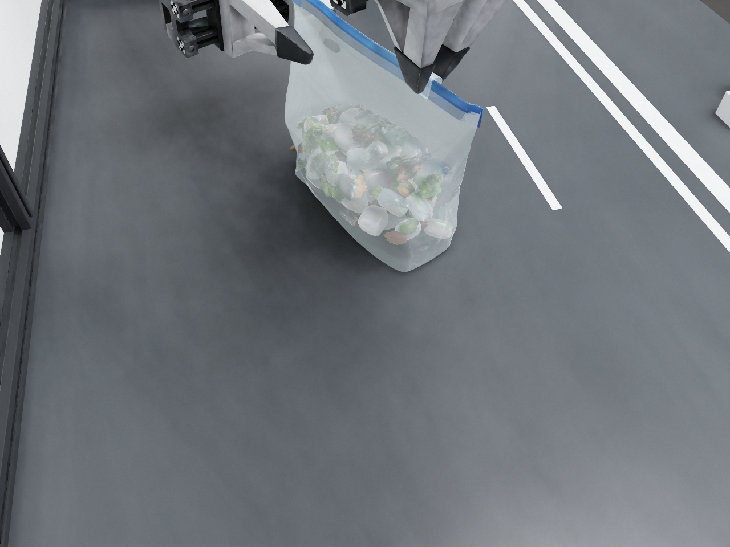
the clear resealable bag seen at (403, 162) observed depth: 16.7 in
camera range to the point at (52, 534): 14.2 in
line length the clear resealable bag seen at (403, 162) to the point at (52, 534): 11.8 in
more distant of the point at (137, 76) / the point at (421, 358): the point at (137, 76)
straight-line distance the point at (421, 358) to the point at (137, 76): 17.0 in
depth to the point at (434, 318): 18.2 in
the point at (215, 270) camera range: 19.3 in
